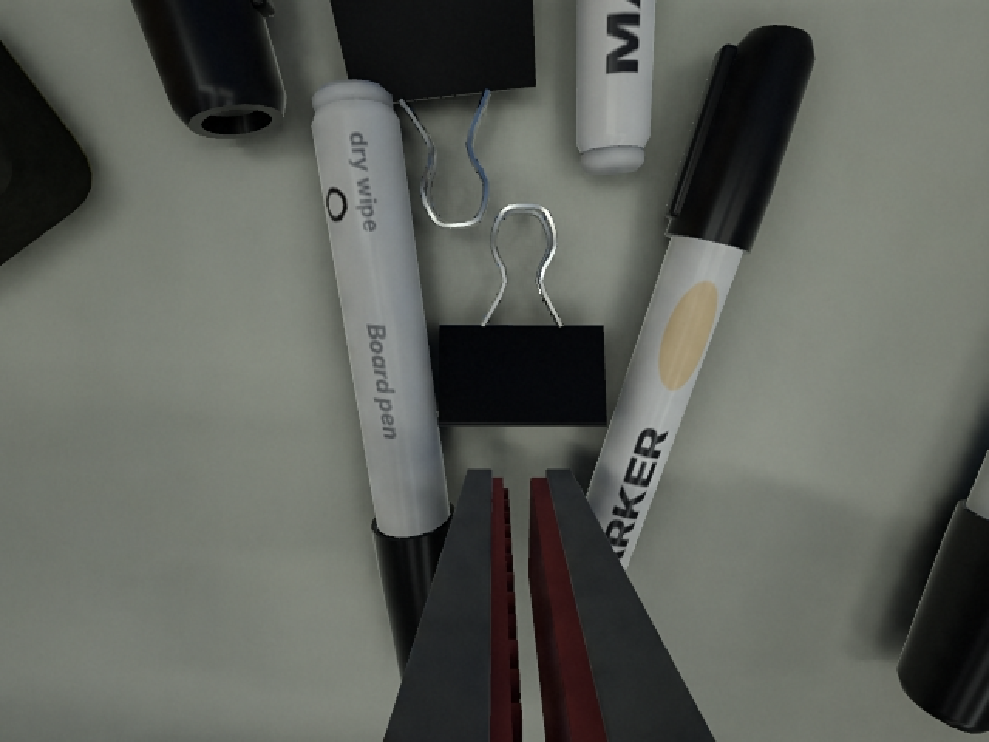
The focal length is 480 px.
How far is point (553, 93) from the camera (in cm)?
9.6
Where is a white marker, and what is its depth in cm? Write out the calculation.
Pixel: (621, 64)
Endpoints: (576, 87), (651, 87)
Apparent size = 651 − 576 = 75 px
Actual size ≈ 1.3 cm
Distance = focal length × actual size / apparent size = 480 × 1.3 / 75 = 8.3 cm
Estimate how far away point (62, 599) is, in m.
0.124
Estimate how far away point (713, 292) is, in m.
0.090
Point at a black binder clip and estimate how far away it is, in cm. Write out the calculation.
Pixel: (529, 394)
Endpoints: (522, 202), (522, 426)
Apparent size = 426 − 202 = 224 px
Actual size ≈ 4.3 cm
Distance = focal length × actual size / apparent size = 480 × 4.3 / 224 = 9.2 cm
